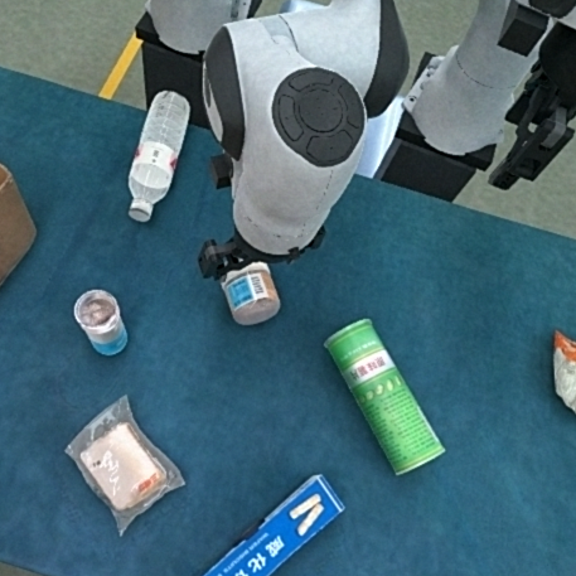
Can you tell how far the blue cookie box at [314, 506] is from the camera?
It's about 66.6 cm away.
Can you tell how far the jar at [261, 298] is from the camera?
It's about 74.1 cm away.
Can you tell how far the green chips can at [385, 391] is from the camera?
It's about 71.7 cm away.
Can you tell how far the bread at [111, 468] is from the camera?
It's about 63.3 cm away.
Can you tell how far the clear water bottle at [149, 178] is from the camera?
It's about 79.8 cm away.
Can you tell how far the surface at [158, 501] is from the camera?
It's about 68.1 cm away.
